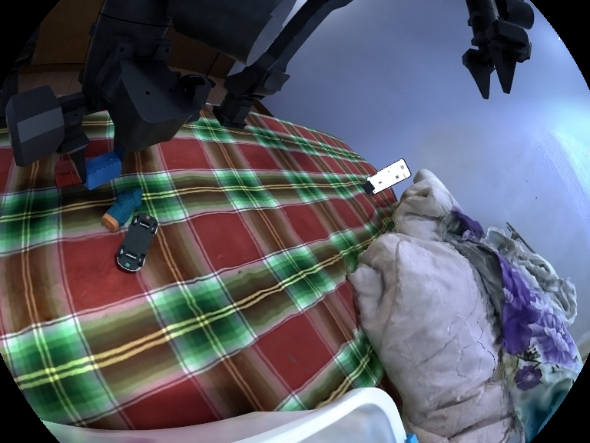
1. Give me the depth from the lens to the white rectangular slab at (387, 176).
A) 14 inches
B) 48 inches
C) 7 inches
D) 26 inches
D
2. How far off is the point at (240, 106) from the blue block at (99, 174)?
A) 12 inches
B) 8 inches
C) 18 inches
A
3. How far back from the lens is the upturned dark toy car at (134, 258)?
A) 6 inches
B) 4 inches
A
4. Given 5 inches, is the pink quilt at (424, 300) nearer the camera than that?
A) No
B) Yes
A
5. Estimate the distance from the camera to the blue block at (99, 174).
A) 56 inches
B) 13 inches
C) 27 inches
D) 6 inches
D
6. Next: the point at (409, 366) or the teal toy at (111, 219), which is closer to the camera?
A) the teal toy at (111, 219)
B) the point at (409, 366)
A
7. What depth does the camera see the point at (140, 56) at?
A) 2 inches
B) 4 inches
B
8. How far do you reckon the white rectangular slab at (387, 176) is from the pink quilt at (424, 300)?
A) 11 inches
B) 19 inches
B
